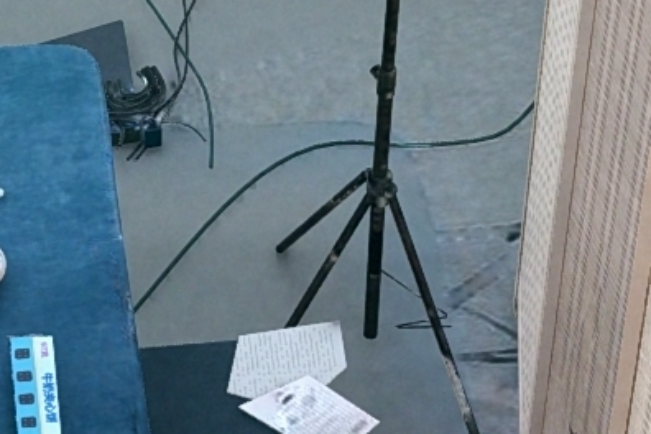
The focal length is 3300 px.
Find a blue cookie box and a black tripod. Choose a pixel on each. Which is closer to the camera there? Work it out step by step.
Blue cookie box: pixel (35, 359), depth: about 405.7 cm
Black tripod: pixel (382, 184), depth: about 488.1 cm
Depths: 405.7 < 488.1
Answer: blue cookie box
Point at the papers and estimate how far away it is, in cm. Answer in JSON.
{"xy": [295, 411], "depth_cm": 442.3}
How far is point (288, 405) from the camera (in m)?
4.43
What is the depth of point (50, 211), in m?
4.31
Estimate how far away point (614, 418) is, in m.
3.25
